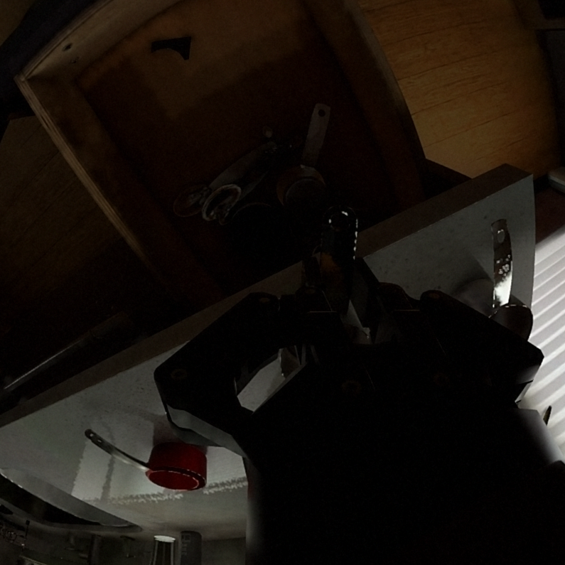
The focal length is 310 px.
which one is more distant point (223, 32) or point (163, 308)
Answer in a sentence.
Answer:
Comparing how far point (223, 32) and point (163, 308) are from the camera, the farther is point (163, 308).
From this vantage point, how far off is the metal measuring cup at (310, 190) in mm? Answer in a sentence.
Answer:
Looking through the camera, the metal measuring cup at (310, 190) is about 303 millimetres away.
what depth is point (21, 338) at
Give it in mm. Answer in a sentence.
Answer:
The distance between the lens and point (21, 338) is 758 millimetres.
